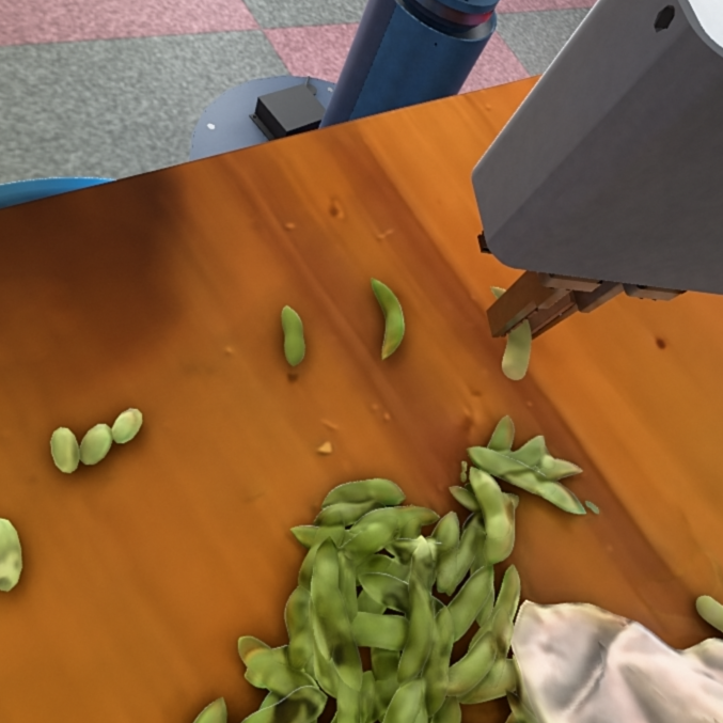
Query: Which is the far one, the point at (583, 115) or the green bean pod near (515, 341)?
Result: The green bean pod near (515, 341).
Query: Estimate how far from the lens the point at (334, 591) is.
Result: 20.4 centimetres.
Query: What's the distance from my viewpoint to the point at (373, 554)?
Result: 23.5 centimetres.
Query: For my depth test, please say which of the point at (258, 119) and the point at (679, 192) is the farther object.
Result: The point at (258, 119).
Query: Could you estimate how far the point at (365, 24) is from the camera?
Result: 68.8 centimetres.
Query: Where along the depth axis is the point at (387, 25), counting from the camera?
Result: 65.4 centimetres.
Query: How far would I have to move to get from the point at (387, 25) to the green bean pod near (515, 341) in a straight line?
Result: 55.7 centimetres.
